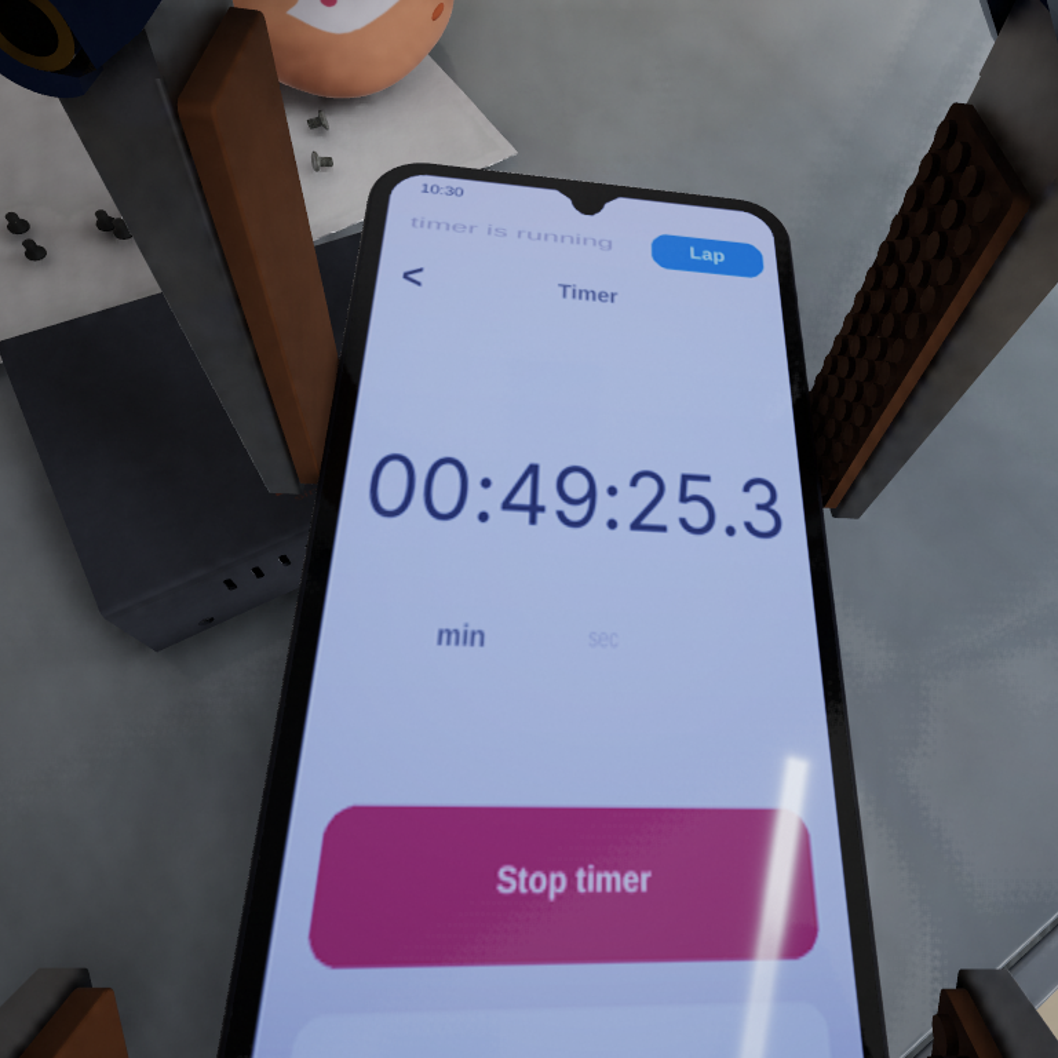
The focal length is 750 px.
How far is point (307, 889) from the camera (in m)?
0.084
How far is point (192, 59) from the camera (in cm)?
6.6
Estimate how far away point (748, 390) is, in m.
0.120
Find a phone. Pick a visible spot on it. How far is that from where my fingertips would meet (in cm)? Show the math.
Where the fingertips would meet: at (538, 960), depth ≈ 8.3 cm
Phone: at (513, 664), depth ≈ 9.7 cm
Ahead = object depth − fingertip depth = 9.7 − 8.3 = 1.4 cm
Right of the fingertips ≈ -0.5 cm
Down from the fingertips ≈ -3.0 cm
Straight-line distance = √(ahead² + right² + down²) = √(1.4² + (-0.5)² + (-3.0)²) = 3.3 cm
